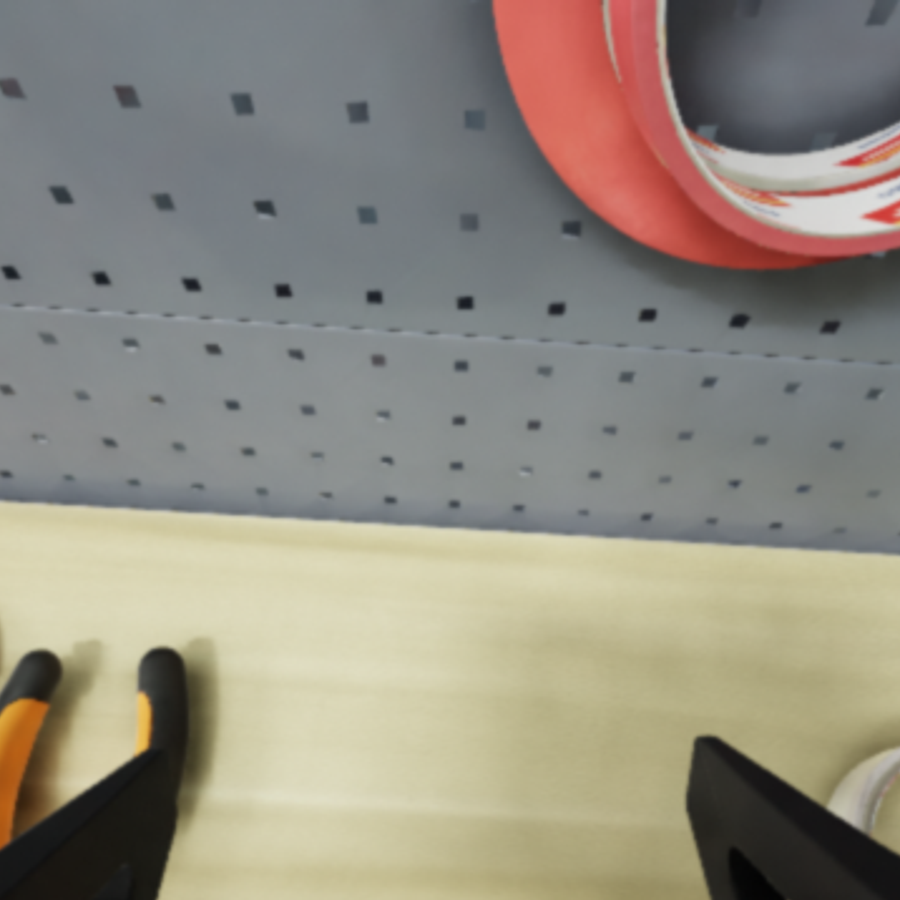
[request] What's the remaining forward stroke to point (564, 262)?
[reply] 3.6 inches.
[request] Find the gripper displacement, left-right and up-down in the camera view, that aligns it with point (564, 262).
[reply] Right by 1.3 inches, then up by 2.7 inches.
[request] Should the TCP slide left or right to align with point (395, 569)?
[reply] Left.
[request] If the hand keeps moving straight where it points, how far until the fingertips are level with point (395, 569)?
[reply] 5.5 inches.
